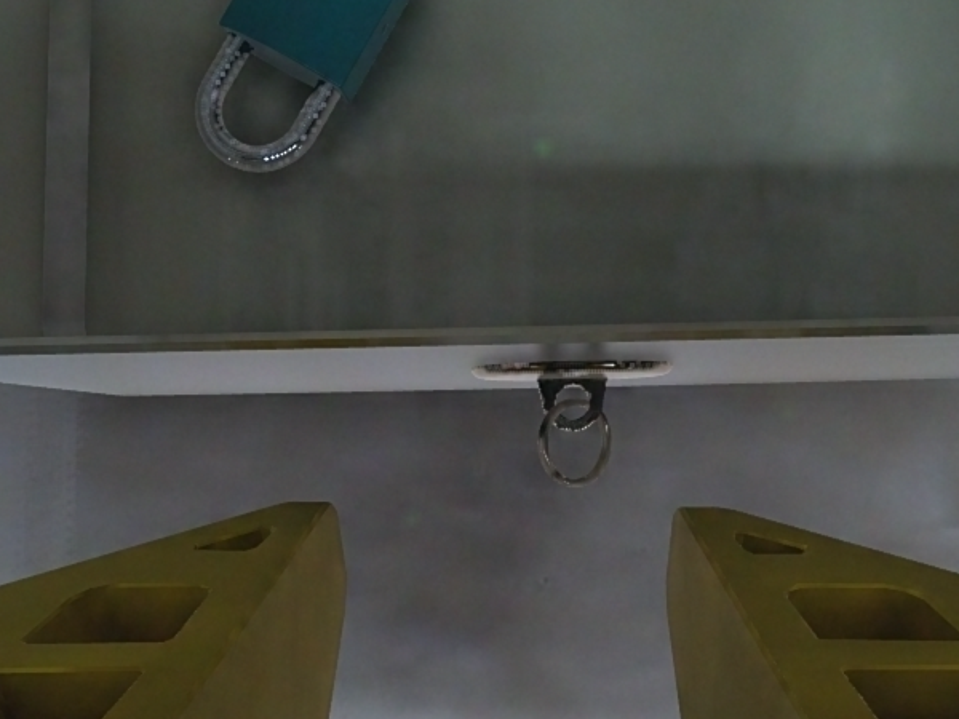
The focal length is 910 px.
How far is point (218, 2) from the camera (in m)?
0.156
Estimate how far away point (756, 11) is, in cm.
15.3
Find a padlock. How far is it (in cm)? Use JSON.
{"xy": [333, 19], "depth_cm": 14.2}
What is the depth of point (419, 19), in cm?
15.5
